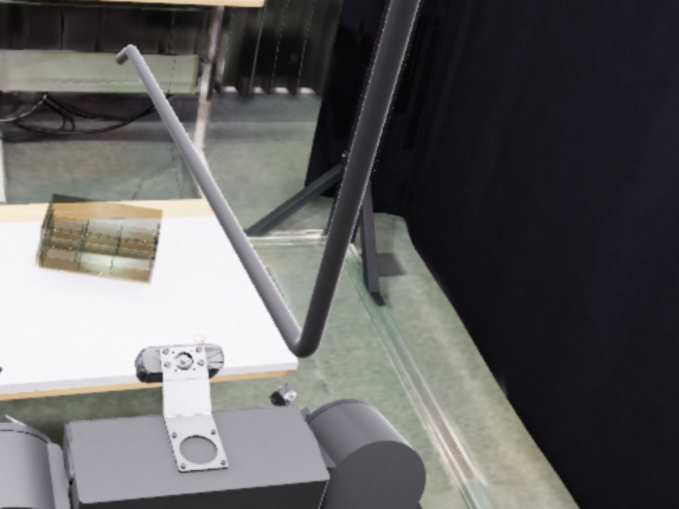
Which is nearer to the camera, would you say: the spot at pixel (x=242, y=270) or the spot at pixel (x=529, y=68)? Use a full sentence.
Comparing the spot at pixel (x=242, y=270) with the spot at pixel (x=529, y=68), the nearer to the camera is the spot at pixel (x=242, y=270).
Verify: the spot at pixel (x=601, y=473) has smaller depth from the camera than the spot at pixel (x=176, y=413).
nope
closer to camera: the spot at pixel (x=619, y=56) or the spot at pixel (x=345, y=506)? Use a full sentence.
Checking the spot at pixel (x=619, y=56) against the spot at pixel (x=345, y=506), the one with less depth is the spot at pixel (x=345, y=506).
